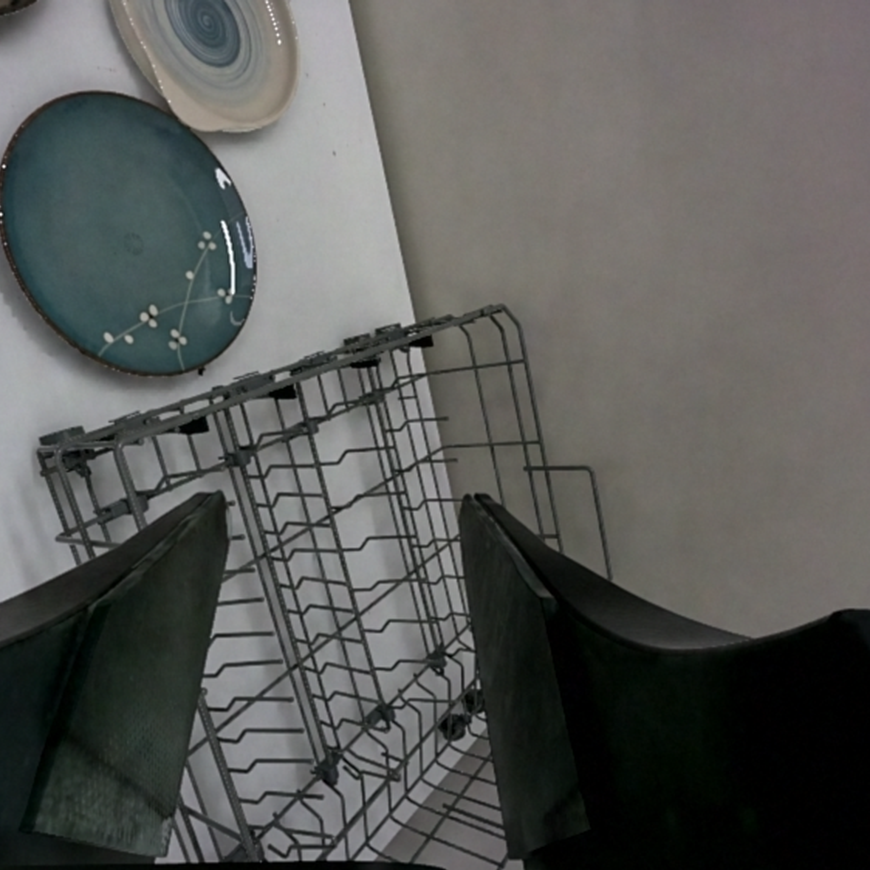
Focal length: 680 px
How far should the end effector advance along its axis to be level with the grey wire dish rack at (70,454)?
19.6 cm
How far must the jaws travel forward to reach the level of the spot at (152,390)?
29.1 cm
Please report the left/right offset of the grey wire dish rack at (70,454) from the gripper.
19.9 cm to the left
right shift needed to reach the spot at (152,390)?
No
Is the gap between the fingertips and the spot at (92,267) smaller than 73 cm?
Yes
